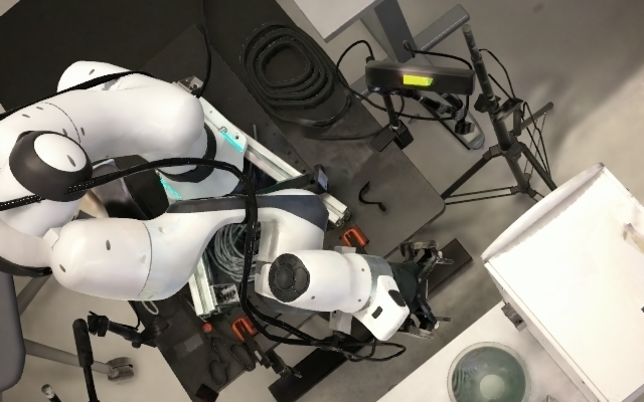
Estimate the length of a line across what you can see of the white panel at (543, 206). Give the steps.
Physical size: about 24.5 cm
Edge pixels: (481, 258), (597, 162)
Size in pixels = sqrt((597 - 481)^2 + (258 - 162)^2) = 151 px
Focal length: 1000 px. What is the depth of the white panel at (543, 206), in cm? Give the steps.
Depth = focal length * physical size / size in pixels = 1000 * 24.5 / 151 = 162.3 cm
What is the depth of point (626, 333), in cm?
156.8
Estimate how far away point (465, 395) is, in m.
2.022
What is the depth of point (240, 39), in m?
2.047
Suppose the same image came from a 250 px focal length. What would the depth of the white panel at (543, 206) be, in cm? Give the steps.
Depth = focal length * physical size / size in pixels = 250 * 24.5 / 151 = 40.6 cm
